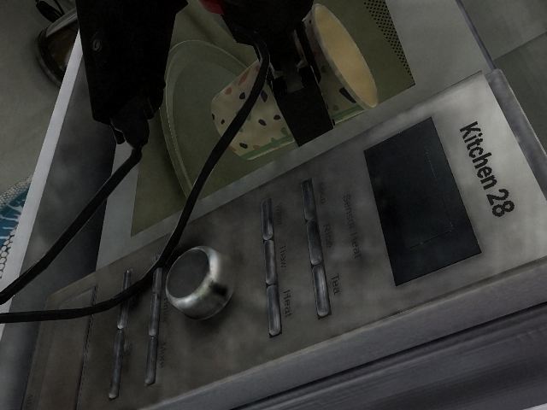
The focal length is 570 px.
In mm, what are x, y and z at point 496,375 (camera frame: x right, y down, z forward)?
(89, 68, 228)

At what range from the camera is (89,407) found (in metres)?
0.25

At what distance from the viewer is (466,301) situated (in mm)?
184

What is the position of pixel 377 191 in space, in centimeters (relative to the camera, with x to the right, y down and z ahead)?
(4.0, -0.5, 21.8)

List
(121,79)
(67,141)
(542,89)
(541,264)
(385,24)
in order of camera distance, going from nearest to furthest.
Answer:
(541,264) < (121,79) < (67,141) < (385,24) < (542,89)

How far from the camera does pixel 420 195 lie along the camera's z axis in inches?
8.08

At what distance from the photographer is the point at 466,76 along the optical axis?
0.26m

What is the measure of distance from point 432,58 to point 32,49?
3.817 feet

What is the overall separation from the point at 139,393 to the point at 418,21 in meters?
0.23

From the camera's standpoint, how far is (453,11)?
29.2 centimetres

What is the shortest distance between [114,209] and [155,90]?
12.4 centimetres

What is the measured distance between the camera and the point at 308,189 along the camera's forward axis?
239mm

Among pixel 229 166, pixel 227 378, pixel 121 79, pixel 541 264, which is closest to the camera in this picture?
pixel 541 264

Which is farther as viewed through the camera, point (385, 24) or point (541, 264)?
point (385, 24)

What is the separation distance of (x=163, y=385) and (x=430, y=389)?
0.11m

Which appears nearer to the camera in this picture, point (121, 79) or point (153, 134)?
point (121, 79)

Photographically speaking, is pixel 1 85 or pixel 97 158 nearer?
pixel 97 158

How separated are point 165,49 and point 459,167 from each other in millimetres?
169

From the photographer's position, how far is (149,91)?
0.28 meters

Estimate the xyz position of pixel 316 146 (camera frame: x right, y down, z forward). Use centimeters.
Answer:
(2.3, -3.1, 29.9)

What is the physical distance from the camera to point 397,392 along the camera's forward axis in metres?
0.23

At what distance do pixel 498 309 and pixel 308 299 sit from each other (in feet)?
0.21

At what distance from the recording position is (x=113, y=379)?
247mm
